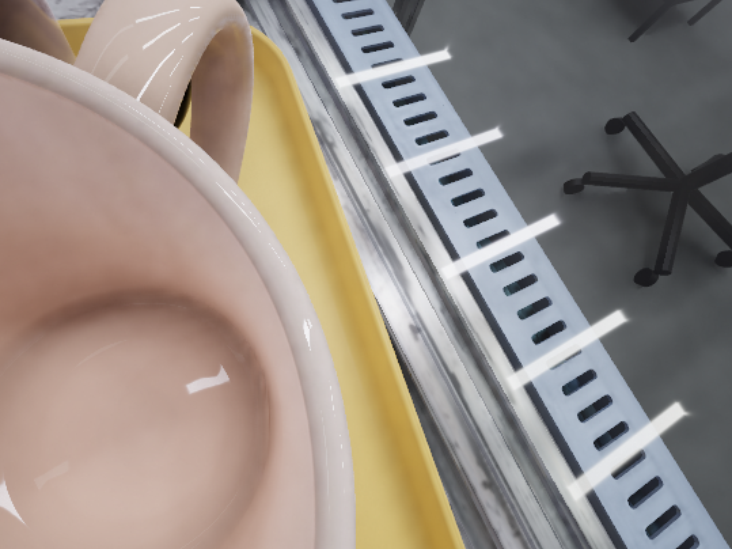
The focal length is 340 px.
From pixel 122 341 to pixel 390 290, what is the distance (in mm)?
96

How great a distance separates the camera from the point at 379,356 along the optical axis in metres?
0.114

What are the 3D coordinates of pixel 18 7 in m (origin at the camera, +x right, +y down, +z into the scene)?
(-0.073, -0.055, 0.064)

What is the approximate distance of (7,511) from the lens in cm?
7.0

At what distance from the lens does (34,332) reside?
0.265 ft

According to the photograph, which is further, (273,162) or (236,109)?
(273,162)

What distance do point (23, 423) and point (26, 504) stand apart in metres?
0.021

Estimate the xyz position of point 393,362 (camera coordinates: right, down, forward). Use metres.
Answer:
(0.007, 0.029, 0.111)

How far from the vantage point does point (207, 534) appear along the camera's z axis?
0.081 metres

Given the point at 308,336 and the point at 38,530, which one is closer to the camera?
the point at 308,336

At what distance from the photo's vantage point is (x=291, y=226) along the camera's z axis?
12.9 centimetres

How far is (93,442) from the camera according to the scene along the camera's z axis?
0.083 meters

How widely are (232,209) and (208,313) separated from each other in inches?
3.05

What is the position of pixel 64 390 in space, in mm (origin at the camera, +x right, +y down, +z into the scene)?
(-88, 34, 85)

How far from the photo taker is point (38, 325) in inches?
3.18

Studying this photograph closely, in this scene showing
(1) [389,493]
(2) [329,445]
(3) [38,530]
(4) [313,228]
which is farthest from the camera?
(4) [313,228]

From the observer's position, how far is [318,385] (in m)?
0.028

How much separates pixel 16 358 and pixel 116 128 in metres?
0.093

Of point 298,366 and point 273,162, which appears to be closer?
point 298,366

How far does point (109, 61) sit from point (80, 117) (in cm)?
1.6

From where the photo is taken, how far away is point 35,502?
0.074 m

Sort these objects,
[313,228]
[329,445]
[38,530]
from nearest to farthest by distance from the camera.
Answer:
[329,445], [38,530], [313,228]
